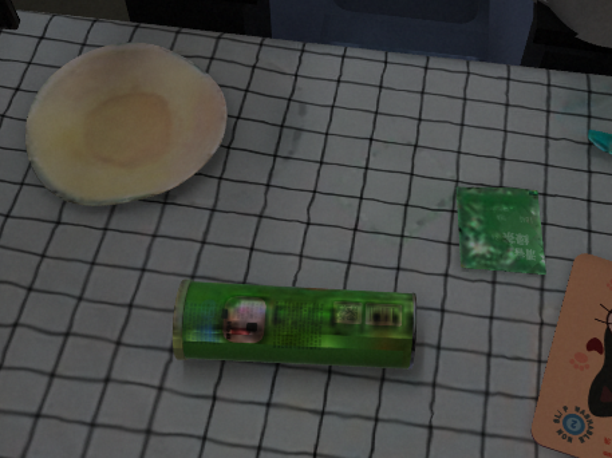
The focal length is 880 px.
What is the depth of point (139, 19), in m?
1.067
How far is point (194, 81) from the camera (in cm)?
95.8
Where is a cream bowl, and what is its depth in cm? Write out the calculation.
Position in the image: (90, 150)
Edges: (26, 155), (220, 90)
Span in pixels = sqrt((220 - 26)^2 + (155 - 90)^2) = 205 px
Physical span: about 20.5 cm
Distance from the camera = focal length * physical span / span in pixels = 880 * 20.5 / 205 = 88.0 cm
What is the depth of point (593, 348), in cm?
83.8
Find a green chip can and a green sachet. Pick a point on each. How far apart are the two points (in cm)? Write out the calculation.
Green chip can: at (320, 330), depth: about 75.4 cm
Green sachet: at (500, 224), depth: about 90.1 cm
Difference across the image: about 18.9 cm
Depth difference = 90.1 - 75.4 = 14.7 cm
Straight-line distance = sqrt(difference across the image^2 + depth difference^2) = sqrt(18.9^2 + 14.7^2) = 23.9 cm
